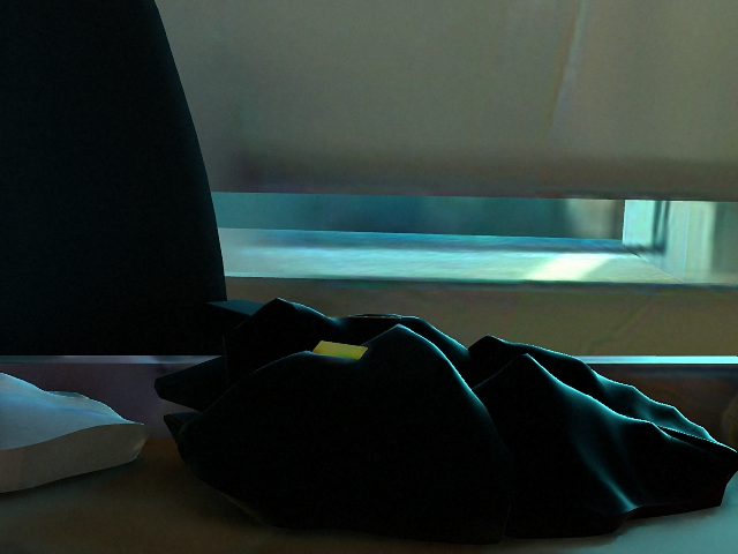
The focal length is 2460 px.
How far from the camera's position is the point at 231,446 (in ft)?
5.907

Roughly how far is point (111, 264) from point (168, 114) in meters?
0.174

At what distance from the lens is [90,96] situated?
8.364ft

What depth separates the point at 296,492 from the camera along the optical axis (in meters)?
1.789

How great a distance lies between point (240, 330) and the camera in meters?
1.858

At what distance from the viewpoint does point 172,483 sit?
1.891 m

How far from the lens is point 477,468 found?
5.908 feet

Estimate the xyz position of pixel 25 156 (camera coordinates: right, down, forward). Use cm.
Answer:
(-35.0, -12.3, 250.7)

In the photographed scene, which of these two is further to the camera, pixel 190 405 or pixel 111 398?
pixel 111 398

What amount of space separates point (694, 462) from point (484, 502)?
22.2 cm

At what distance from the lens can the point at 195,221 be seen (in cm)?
257.6

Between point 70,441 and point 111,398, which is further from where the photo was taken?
point 111,398

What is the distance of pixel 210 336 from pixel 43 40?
13.83 inches

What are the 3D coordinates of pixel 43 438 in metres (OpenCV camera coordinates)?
(-0.243, 0.120, 1.831)

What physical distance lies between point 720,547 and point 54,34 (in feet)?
3.396

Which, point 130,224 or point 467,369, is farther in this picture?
point 130,224

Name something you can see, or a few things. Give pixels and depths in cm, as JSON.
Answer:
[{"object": "crumpled black fabric", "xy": [349, 423], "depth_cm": 180.3}]

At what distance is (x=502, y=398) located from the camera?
187.0cm
